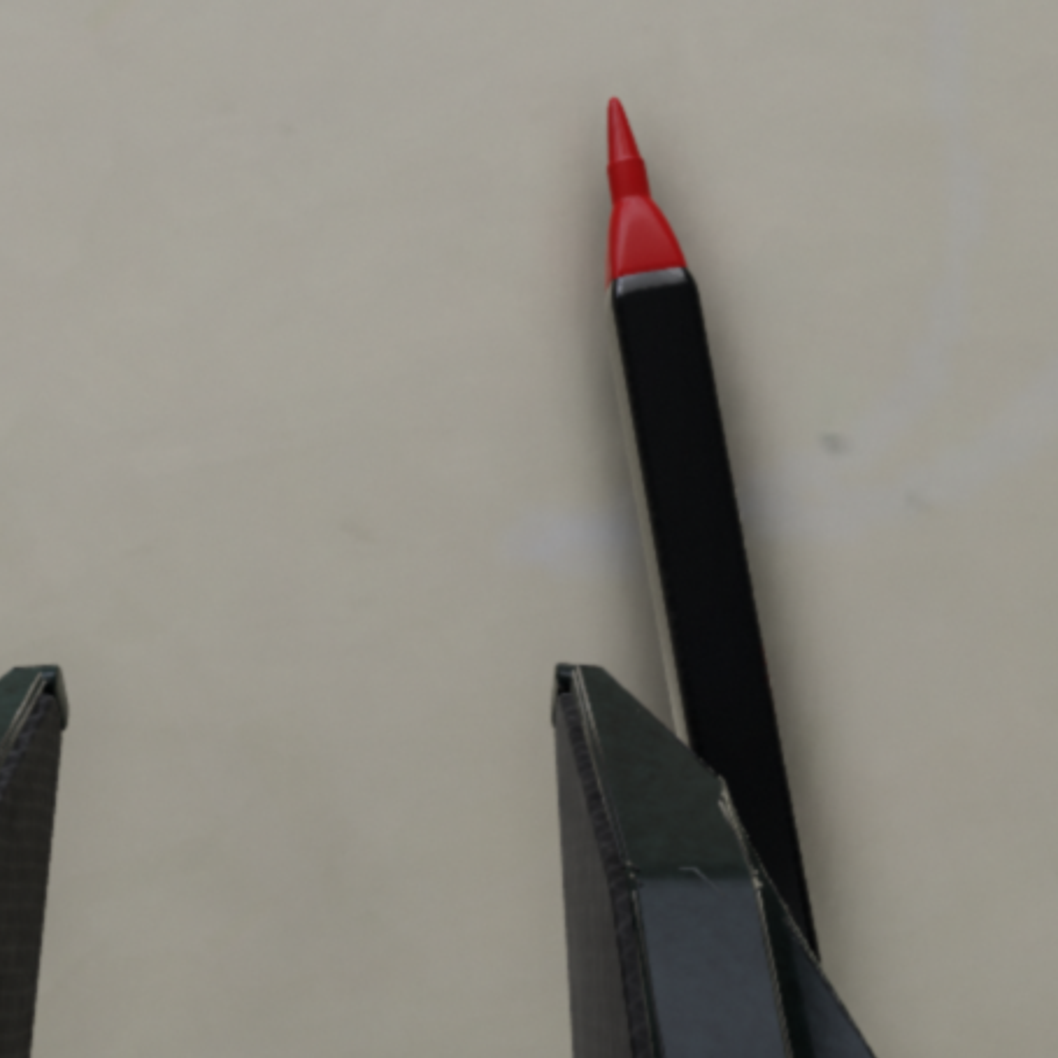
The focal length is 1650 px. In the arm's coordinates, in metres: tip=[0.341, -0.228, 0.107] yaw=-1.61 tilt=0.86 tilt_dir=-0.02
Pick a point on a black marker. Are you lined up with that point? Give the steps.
Black marker: pixel (682, 463)
Going straight down, the gripper lands at: (353, 699)
Error right in the image ≈ 0.036 m
Error up in the image ≈ 0.024 m
Image right, in the arm's axes = (cos(yaw), sin(yaw)) = (cos(-1.61), sin(-1.61)) = (-0.039, -0.999)
Image up, in the arm's axes = (-sin(yaw), cos(yaw)) = (0.999, -0.039)
Move = error right * image right + error up * image up = 0.036 * (-0.039, -0.999) + 0.024 * (0.999, -0.039) = (0.023, -0.037) m
Goal = tip + move = (0.341, -0.228) + (0.023, -0.037) = (0.364, -0.265) m
Distance to move = sqrt(0.023^2 + (-0.037)^2) = 0.044 m
Lined up (within 0.02 m)? 0.044 >= 0.02, so no
